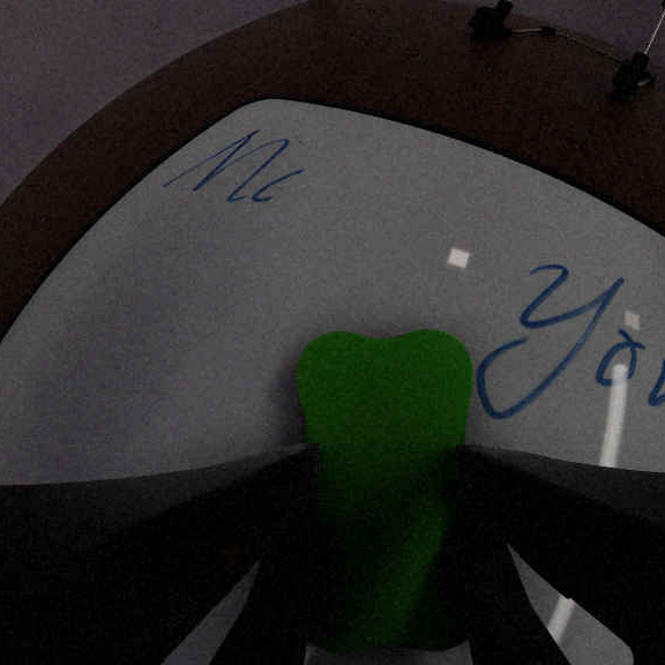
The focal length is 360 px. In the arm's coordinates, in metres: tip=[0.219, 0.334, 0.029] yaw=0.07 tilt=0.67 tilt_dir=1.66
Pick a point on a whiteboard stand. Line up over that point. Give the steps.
Whiteboard stand: at (484, 25)
Where the gripper would land: (387, 478)
Gap right in the picture ≈ 0.095 m
Gap up in the picture ≈ 0.362 m
Picture right, in the arm's axes = (cos(yaw), sin(yaw)) = (cos(0.07), sin(0.07)) = (0.998, 0.070)
Picture up, in the arm's axes = (-sin(yaw), cos(yaw)) = (-0.070, 0.998)
Move = gap right · picture right + gap up · picture up = 0.095 · (0.998, 0.070) + 0.362 · (-0.070, 0.998) = (0.069, 0.368) m
New position = tip + move = (0.219, 0.334) + (0.069, 0.368) = (0.288, 0.702) m
Distance to move = √(0.069² + 0.368²) = 0.374 m
Lined up before moving (within 0.02 m)? 0.374 ≥ 0.02, so no
